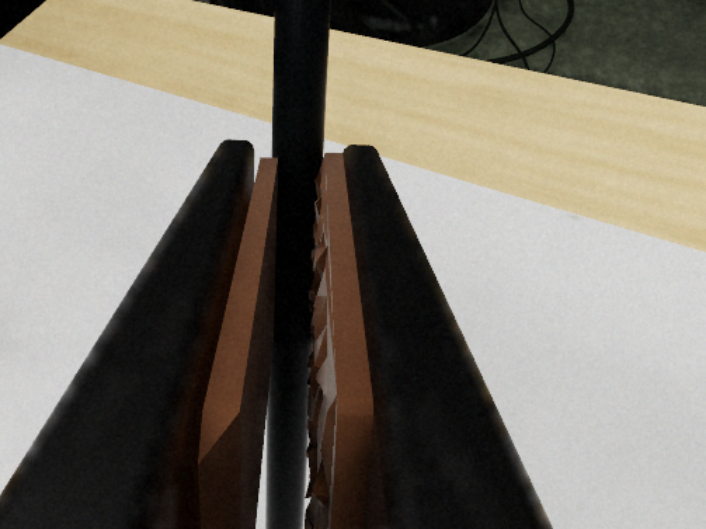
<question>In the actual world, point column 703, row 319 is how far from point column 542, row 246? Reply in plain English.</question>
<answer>About 0.059 m.</answer>
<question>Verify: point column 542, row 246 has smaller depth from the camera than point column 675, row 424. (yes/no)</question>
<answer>No</answer>
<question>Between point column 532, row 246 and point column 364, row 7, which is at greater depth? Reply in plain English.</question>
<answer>Point column 364, row 7 is farther.</answer>
